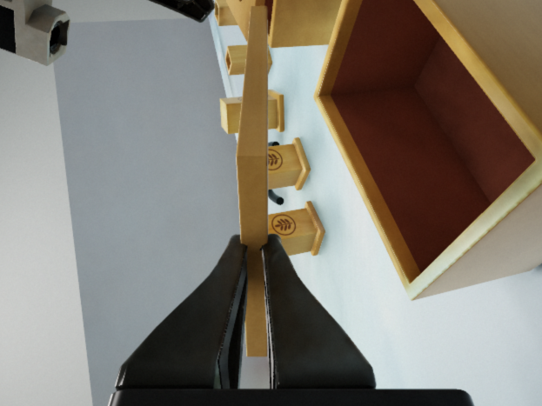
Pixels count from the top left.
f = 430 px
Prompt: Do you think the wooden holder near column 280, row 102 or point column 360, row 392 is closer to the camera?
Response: Looks like point column 360, row 392.

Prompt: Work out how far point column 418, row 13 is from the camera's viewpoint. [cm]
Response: It's roughly 27.2 cm from the lens.

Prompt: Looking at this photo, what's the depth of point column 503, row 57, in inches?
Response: Roughly 6.6 in.

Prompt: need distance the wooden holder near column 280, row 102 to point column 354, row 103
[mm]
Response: It's about 321 mm.

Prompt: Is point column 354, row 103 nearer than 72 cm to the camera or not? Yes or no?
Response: yes

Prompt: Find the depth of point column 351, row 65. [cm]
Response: Approximately 29.2 cm.

